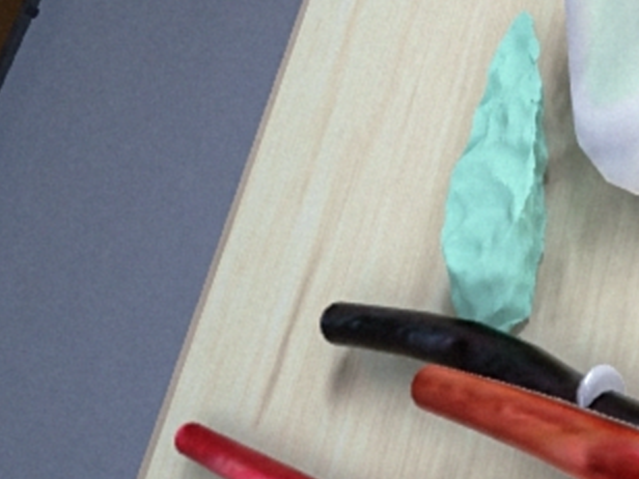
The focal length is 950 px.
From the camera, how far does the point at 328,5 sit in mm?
336

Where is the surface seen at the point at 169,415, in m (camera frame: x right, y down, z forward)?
(-0.046, 0.055, 0.295)

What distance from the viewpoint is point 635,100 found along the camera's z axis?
167 millimetres

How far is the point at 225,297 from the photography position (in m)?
0.30

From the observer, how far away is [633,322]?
7.02 inches

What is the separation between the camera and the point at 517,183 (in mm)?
200

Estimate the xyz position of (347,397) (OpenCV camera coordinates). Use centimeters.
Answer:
(0.7, 3.9, 23.4)

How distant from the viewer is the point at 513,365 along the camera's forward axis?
17.8cm

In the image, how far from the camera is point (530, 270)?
7.85 inches

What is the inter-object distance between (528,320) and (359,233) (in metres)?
0.07

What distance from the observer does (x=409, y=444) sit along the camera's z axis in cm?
21.0

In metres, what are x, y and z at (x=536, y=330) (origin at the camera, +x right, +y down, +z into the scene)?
(0.046, 0.019, 0.196)

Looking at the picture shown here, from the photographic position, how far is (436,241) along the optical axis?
0.769 feet
